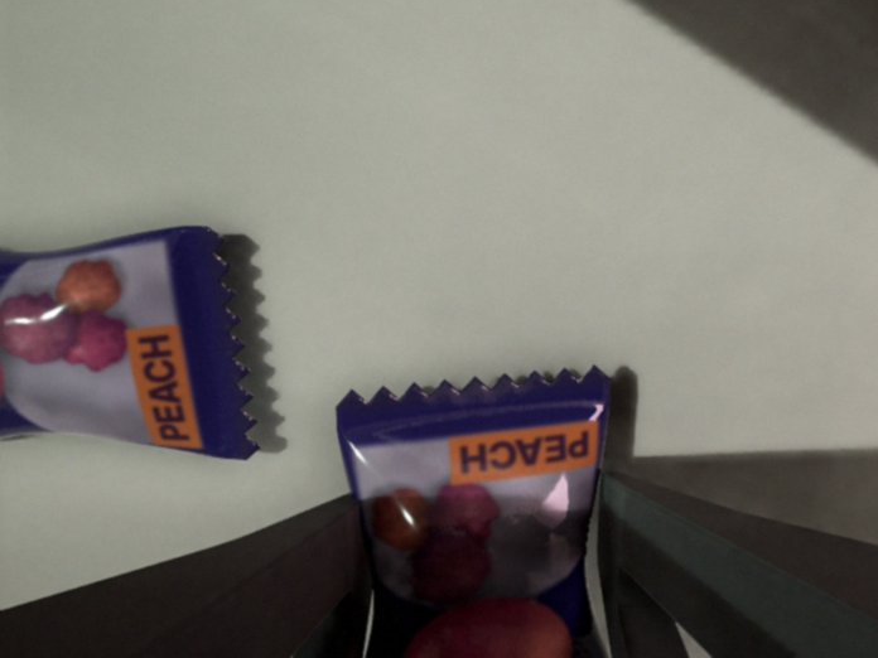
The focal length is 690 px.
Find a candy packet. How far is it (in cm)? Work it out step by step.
Pixel: (466, 472)
Edges: (359, 511), (592, 511)
Span in pixels = 592 - 359 = 233 px
Real span ≈ 3.0 cm
Depth = focal length × real span / span in pixels = 690 × 3.0 / 233 = 8.9 cm
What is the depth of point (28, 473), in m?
0.113
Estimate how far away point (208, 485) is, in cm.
11.4
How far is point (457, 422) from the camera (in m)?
0.090
